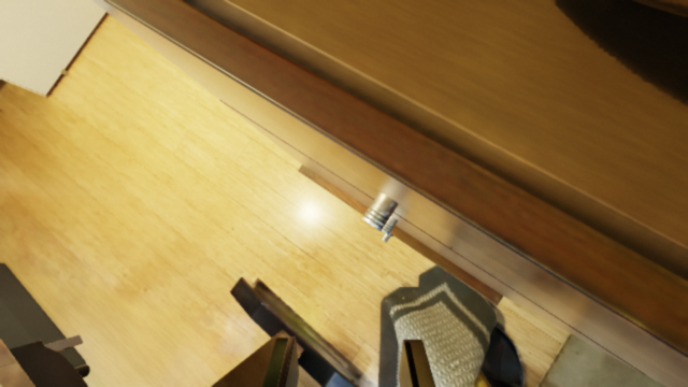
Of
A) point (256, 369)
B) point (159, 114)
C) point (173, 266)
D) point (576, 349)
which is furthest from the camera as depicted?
point (159, 114)

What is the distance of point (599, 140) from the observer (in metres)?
0.066

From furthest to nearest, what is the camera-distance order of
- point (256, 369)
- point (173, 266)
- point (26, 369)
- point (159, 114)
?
1. point (159, 114)
2. point (173, 266)
3. point (256, 369)
4. point (26, 369)

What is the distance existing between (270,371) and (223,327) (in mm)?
1333

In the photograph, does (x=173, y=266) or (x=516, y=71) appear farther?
(x=173, y=266)

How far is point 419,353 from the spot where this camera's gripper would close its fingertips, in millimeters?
27

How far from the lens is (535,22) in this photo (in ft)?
0.237

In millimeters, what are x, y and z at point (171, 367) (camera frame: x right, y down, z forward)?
(-742, 746, 1232)

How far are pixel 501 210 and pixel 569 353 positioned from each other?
1.273 meters

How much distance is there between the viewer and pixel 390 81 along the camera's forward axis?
77mm

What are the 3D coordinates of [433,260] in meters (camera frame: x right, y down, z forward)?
(0.128, 0.096, 0.410)

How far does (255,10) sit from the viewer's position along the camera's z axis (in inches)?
3.45

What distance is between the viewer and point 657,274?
2.71 inches

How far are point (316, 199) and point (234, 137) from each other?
504 mm

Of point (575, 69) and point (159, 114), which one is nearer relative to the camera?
point (575, 69)

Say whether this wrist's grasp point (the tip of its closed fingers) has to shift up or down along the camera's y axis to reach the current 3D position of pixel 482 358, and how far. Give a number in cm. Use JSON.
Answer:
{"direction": "down", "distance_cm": 44.0}

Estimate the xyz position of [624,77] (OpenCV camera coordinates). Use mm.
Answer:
(65, -27, 67)

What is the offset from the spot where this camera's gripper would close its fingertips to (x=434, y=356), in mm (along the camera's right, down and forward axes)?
(280, 445, 781)

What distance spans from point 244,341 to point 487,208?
134.8 centimetres

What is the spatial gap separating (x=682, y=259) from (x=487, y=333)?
3.450 ft

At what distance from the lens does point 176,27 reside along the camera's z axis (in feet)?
0.350

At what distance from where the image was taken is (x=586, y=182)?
0.213ft

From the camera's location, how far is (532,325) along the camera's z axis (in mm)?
1015

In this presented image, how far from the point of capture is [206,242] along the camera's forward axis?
1291 millimetres

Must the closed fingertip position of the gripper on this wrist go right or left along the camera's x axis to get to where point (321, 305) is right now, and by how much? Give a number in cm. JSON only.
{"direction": "left", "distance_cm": 9.0}

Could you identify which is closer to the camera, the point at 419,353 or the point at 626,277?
the point at 626,277
